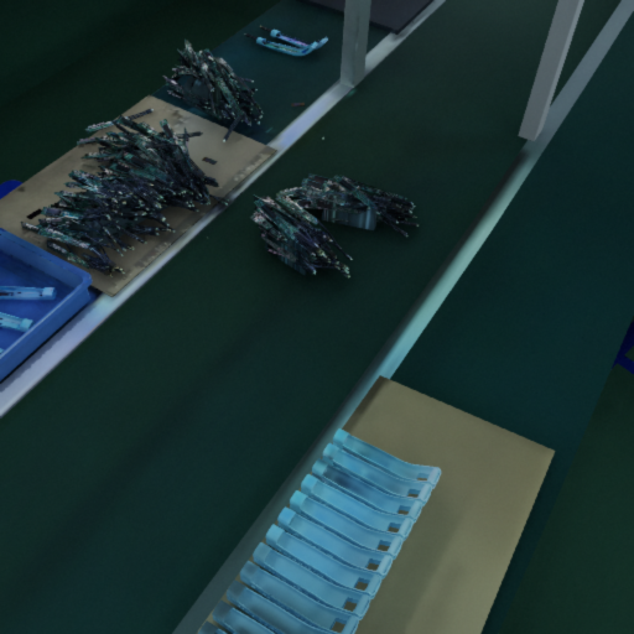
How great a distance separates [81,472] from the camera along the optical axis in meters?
1.012

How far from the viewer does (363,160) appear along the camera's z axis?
1.503m

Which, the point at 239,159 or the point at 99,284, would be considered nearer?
the point at 99,284

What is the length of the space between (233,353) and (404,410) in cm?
29.5

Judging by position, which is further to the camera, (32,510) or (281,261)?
(281,261)

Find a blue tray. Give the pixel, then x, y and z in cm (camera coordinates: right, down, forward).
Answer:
[31,261], at (-50.8, -9.8, 124.9)

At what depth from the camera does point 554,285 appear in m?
1.277

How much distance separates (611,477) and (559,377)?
0.952 meters

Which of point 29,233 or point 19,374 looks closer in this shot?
point 19,374

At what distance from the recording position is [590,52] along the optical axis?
5.967ft

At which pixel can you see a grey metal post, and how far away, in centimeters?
(362, 10), 153.7 centimeters

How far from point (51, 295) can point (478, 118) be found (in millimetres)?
1018

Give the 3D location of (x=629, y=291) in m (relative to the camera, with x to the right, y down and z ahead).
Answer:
(0.567, -0.046, 1.273)

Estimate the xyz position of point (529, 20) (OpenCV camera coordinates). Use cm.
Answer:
(58.3, -81.5, 192.9)

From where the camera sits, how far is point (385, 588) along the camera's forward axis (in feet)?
2.980

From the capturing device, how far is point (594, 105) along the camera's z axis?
166.0cm

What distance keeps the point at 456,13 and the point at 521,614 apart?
1580 mm

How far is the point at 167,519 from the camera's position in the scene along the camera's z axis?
0.970 metres

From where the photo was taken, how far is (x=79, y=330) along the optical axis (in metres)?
1.174
